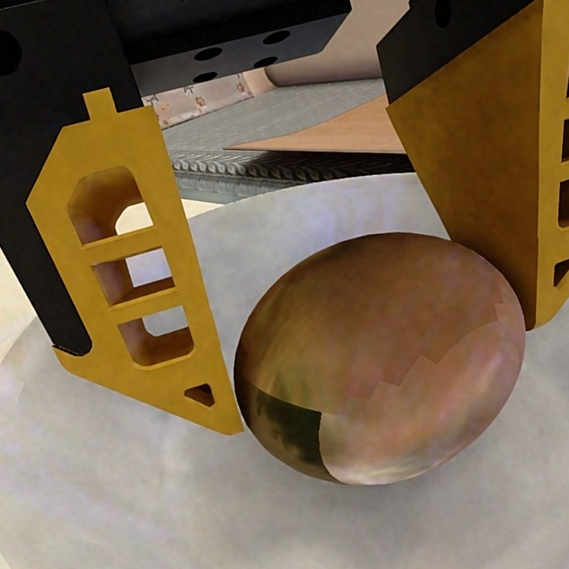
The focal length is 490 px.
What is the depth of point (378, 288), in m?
0.085
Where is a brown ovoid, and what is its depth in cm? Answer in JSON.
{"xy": [387, 345], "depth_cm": 7.9}
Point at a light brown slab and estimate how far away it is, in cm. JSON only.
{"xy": [363, 125], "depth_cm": 73.6}
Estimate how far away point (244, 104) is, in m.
1.203
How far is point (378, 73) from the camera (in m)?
1.121
